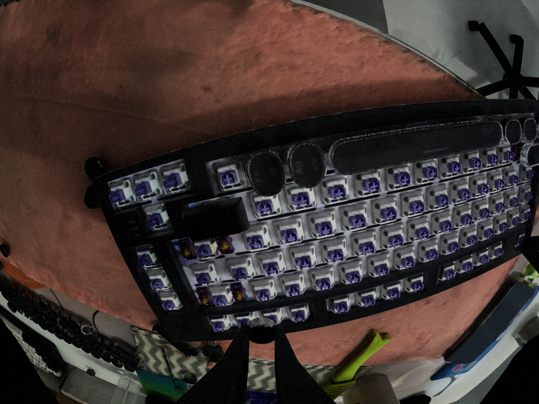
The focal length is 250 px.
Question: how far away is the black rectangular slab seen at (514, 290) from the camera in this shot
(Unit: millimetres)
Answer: 190

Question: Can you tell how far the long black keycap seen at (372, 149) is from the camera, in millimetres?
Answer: 106

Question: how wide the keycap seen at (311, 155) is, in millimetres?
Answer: 17

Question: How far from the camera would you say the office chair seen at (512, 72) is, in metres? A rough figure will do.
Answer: 0.60

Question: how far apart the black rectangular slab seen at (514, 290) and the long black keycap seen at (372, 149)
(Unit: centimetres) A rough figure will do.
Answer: 31

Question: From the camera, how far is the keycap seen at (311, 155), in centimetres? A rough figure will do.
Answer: 11

